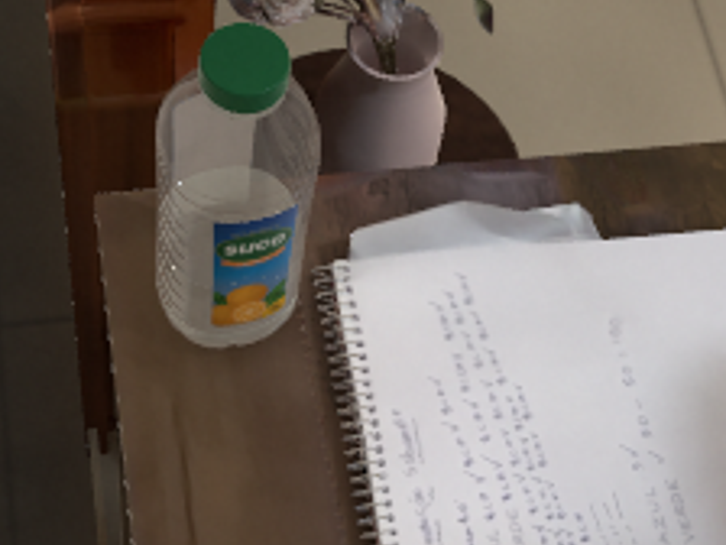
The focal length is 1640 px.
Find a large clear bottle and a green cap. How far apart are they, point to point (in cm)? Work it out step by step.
Large clear bottle: pixel (244, 209), depth ≈ 81.2 cm
Green cap: pixel (241, 72), depth ≈ 76.5 cm
Gap across the image ≈ 6.0 cm
Depth gap = 81.2 − 76.5 = 4.7 cm
Distance = √(gap across the image² + depth gap²) = √(6.0² + 4.7²) = 7.6 cm
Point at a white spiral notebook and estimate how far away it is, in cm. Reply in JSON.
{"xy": [679, 416], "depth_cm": 94.2}
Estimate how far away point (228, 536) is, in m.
0.91
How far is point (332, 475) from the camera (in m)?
0.93
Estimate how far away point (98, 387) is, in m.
1.58
